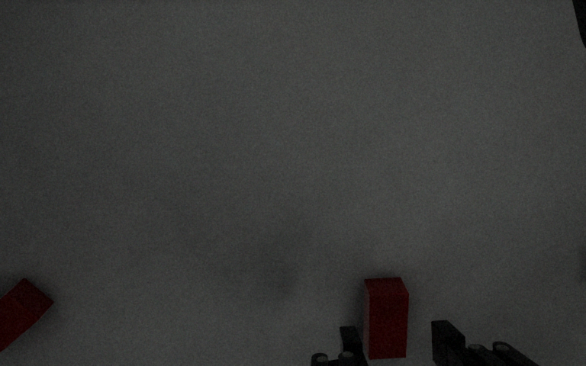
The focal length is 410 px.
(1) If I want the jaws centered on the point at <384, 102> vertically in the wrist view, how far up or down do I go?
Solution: 4.3 inches up
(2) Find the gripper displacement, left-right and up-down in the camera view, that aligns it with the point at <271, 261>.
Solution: 2.2 inches left, 1.2 inches up
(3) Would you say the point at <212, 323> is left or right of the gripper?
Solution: Left
